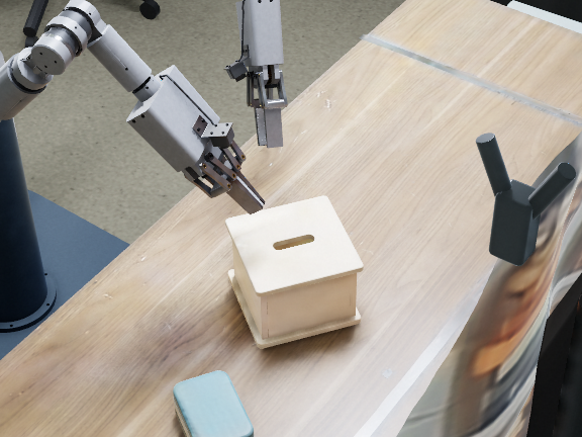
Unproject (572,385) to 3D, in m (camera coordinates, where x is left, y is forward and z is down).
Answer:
(-0.171, 0.812, 0.101)

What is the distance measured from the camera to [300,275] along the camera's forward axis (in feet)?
5.72

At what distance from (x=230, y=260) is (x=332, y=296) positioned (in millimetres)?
202

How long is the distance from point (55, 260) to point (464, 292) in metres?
1.20

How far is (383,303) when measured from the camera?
6.094 feet

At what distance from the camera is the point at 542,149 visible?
209.3 cm

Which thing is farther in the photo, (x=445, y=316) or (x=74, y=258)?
(x=74, y=258)

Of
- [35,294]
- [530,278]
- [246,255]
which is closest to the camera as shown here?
[530,278]

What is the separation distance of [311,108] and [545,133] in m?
0.38

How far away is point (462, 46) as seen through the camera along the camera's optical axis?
229.4 cm

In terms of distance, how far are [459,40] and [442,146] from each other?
28.5 cm

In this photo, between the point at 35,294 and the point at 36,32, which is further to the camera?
the point at 36,32

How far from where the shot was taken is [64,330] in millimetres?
1829

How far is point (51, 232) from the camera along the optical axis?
9.416 ft

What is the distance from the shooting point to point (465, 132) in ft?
6.98

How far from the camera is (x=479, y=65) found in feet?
7.39

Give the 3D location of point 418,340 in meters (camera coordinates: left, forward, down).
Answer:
(-0.173, 1.808, 0.165)
